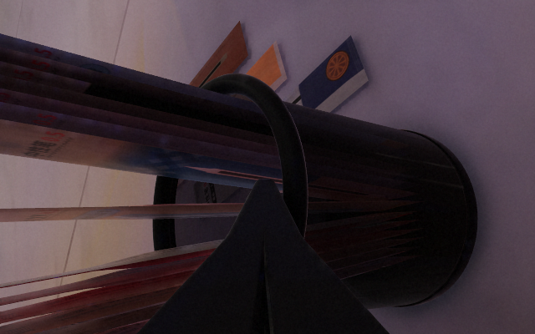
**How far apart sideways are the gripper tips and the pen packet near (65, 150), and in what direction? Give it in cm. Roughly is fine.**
left 6 cm

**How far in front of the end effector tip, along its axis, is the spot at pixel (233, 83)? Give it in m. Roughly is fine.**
0.04 m

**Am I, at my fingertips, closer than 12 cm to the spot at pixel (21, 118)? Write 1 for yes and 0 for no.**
1

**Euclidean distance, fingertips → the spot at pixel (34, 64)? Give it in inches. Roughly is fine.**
3 in

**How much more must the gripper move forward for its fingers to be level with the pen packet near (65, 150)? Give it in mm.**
12 mm

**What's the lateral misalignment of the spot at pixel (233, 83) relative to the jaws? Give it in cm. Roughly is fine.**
left 1 cm

